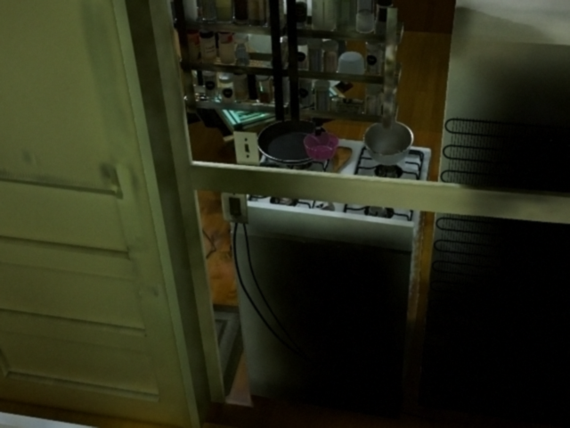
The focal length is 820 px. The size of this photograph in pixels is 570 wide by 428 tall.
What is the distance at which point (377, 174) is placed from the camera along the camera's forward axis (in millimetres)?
3066

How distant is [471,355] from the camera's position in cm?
297.9

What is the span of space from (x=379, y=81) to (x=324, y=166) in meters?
0.80

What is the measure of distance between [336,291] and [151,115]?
3.023 ft

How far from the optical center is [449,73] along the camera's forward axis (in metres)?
2.25

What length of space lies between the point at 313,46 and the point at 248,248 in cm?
80.0

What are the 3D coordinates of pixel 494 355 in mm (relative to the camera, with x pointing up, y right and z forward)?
(-507, 753, 2952)

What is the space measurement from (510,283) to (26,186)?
159.4 centimetres

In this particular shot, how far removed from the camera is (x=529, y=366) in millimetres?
2949

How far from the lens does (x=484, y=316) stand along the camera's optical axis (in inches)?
111.03

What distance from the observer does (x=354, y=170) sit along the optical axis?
2959 millimetres

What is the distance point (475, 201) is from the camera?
2.42m

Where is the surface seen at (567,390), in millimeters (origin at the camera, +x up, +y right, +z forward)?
(-643, 1028, 2991)

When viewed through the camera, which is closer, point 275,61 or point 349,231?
point 275,61

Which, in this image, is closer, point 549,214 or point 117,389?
point 549,214

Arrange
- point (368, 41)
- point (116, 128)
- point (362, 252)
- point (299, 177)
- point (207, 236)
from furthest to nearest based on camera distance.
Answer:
point (207, 236) → point (362, 252) → point (299, 177) → point (116, 128) → point (368, 41)

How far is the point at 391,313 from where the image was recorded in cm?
283.8
